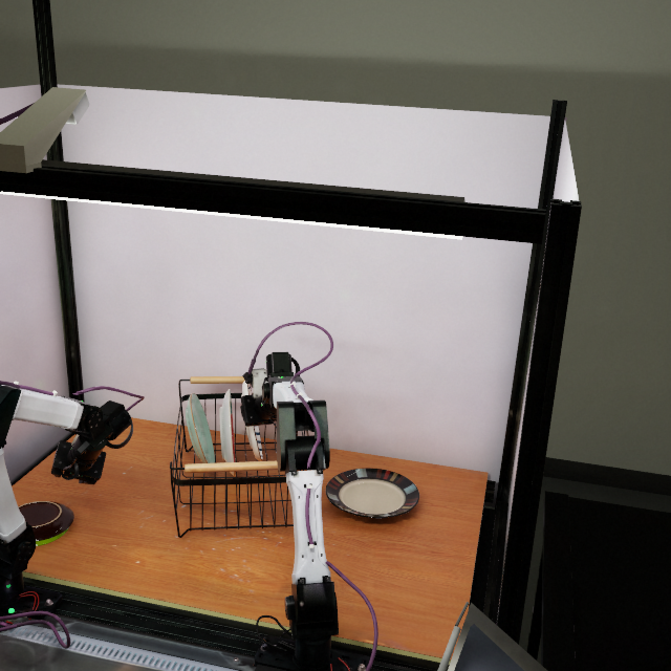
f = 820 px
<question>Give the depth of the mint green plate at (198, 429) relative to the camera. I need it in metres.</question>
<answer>2.06 m</answer>
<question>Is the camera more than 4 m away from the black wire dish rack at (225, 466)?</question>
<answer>no</answer>
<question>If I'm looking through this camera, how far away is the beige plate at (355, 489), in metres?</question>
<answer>2.01 m</answer>
